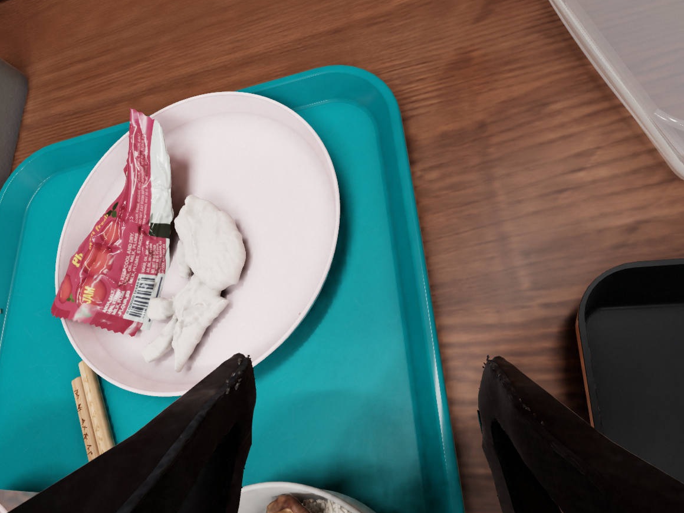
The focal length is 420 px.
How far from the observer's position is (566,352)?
0.194 m

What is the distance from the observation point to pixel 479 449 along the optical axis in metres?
0.193

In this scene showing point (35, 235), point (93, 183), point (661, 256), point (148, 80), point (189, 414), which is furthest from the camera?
point (148, 80)

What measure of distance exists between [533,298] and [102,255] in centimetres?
23.6

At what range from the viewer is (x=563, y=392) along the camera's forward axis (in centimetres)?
19.0

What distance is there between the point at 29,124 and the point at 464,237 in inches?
14.60

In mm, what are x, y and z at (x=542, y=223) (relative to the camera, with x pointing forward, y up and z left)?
(215, 17, -104)

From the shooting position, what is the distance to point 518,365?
0.651 feet

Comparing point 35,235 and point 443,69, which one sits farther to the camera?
point 35,235

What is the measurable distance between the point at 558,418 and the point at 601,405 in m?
0.146

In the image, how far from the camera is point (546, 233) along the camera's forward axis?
21.3cm

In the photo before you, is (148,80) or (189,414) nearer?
(189,414)

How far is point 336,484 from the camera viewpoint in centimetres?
20.1

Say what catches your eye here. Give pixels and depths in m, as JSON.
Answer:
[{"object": "red candy wrapper", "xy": [115, 252], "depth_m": 0.245}, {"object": "wooden chopstick", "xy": [96, 413], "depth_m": 0.244}]

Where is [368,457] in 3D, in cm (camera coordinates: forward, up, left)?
(20.1, -9.7, -1.3)

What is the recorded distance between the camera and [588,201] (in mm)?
212

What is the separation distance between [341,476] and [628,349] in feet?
0.476

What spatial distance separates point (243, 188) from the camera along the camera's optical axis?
0.267 meters
